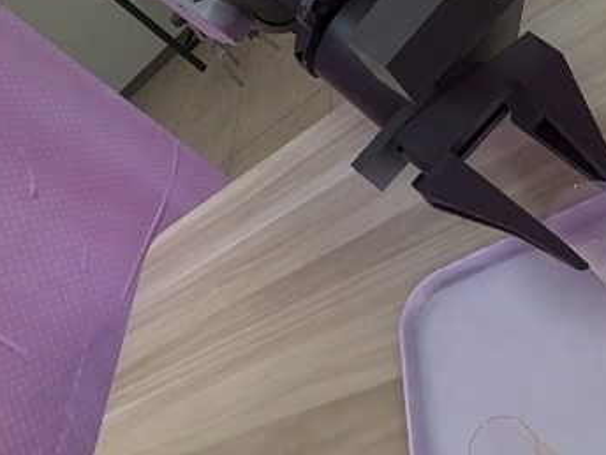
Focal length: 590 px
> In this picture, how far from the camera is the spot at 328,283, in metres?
0.501 metres
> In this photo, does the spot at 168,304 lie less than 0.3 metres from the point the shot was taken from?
No
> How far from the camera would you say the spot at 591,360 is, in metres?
0.312 metres
